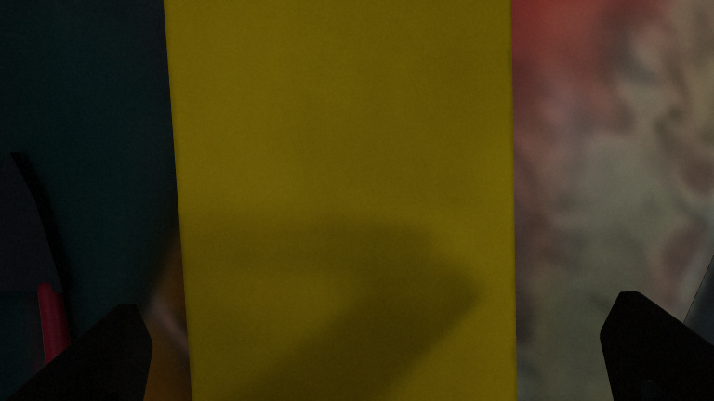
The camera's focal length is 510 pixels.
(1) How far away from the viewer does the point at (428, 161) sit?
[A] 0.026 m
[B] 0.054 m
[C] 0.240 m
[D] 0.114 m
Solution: D
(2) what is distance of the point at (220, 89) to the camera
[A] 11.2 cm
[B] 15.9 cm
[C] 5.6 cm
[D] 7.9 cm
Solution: A
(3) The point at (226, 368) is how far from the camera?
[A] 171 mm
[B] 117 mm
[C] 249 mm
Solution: B
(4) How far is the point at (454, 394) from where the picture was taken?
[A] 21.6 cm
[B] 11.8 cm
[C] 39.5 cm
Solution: B
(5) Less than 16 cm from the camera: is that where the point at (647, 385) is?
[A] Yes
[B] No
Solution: A
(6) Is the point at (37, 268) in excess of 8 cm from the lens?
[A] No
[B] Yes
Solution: B
